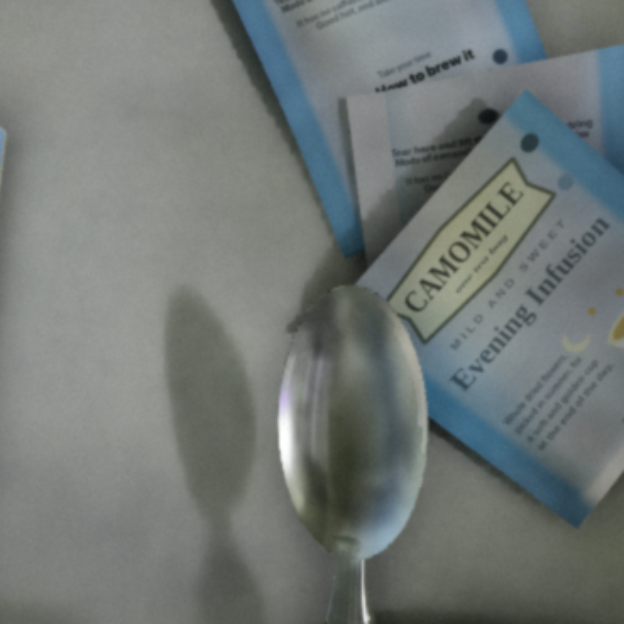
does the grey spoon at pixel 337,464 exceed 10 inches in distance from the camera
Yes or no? No.
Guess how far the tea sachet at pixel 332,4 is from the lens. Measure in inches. About 6.9 inches.
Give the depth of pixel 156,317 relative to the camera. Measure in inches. About 6.8 inches.
